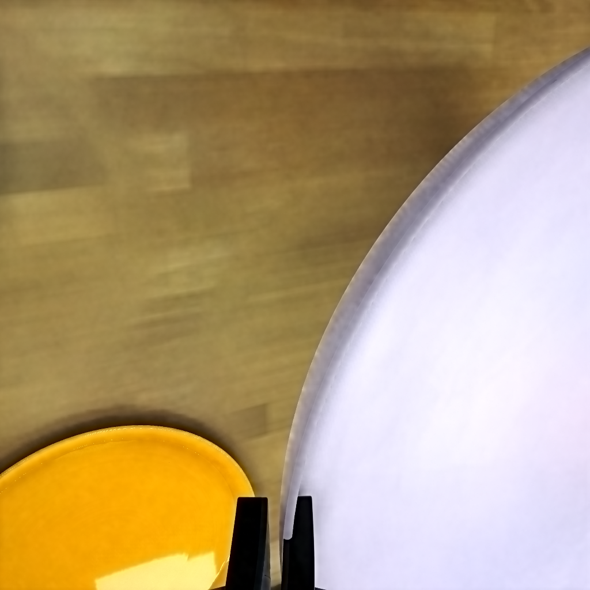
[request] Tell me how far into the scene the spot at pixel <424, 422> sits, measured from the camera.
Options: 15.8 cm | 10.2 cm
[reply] 15.8 cm
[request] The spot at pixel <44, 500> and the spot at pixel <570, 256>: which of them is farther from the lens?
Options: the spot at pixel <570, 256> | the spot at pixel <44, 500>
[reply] the spot at pixel <44, 500>
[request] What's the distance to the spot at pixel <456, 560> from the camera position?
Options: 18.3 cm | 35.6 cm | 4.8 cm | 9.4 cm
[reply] 18.3 cm
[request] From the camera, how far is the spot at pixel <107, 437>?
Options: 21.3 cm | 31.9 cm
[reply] 31.9 cm
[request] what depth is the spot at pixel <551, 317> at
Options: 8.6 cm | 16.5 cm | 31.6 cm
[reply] 16.5 cm
